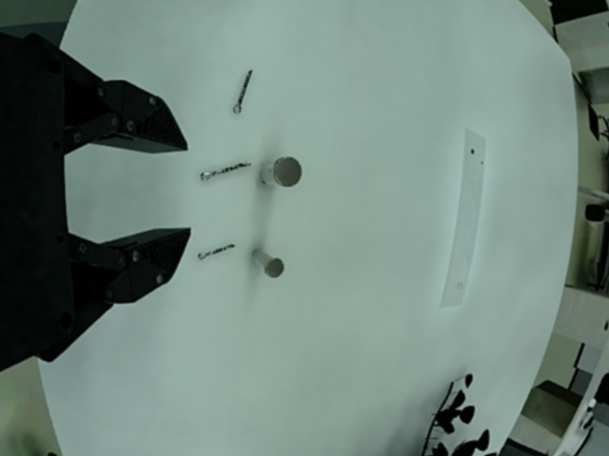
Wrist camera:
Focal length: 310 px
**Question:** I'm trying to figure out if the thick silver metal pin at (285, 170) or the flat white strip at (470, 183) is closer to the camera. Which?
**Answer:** the thick silver metal pin

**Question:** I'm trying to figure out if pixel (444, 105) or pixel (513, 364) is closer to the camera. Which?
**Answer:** pixel (444, 105)

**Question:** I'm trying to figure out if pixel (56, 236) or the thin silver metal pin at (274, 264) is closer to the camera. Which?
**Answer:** pixel (56, 236)

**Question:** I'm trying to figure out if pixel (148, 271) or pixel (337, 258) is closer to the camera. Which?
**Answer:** pixel (148, 271)

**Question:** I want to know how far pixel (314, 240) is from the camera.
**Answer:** 35.4 centimeters

